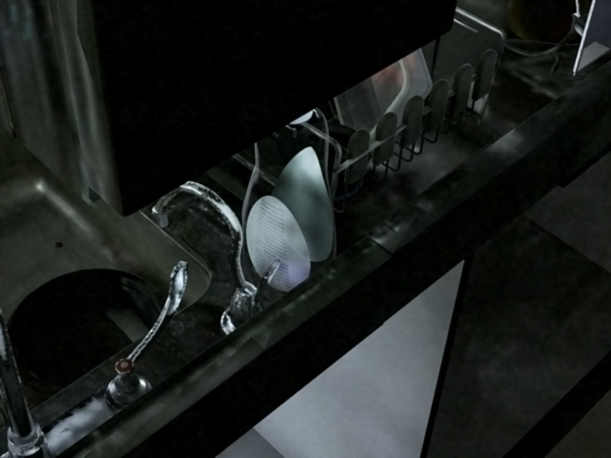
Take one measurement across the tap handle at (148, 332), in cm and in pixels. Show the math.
Actual span ≈ 11.7 cm
Endpoints: (120, 379), (187, 268)
Span in the image = √((187 − 120)² + (379 − 268)²) = 130 px
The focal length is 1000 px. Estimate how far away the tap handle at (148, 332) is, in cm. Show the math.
Depth = focal length × actual span / span in the image = 1000 × 11.7 / 130 = 90.0 cm
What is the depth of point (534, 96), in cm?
131.0
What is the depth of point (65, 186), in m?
1.274
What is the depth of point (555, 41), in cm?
138.3
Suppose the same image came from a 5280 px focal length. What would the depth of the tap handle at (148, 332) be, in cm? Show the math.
Depth = focal length × actual span / span in the image = 5280 × 11.7 / 130 = 475.2 cm
